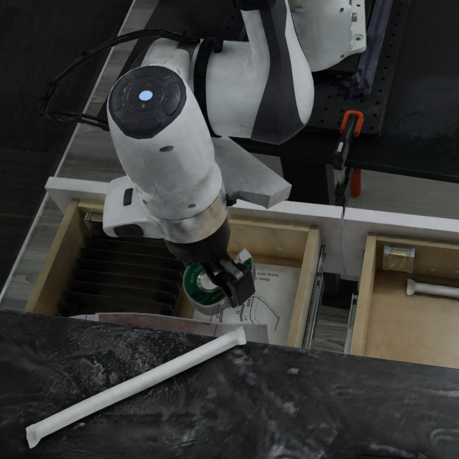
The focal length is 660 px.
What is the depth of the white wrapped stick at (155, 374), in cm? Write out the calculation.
Physical size: about 23.9 cm
Opposite edges: (27, 438), (244, 332)
Size in the image = sqrt((244 - 27)^2 + (438 - 332)^2) = 242 px
Depth = focal length * physical size / size in the image = 660 * 23.9 / 242 = 65.2 cm
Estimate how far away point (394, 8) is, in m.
1.12
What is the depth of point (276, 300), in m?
0.90
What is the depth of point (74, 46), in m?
2.21
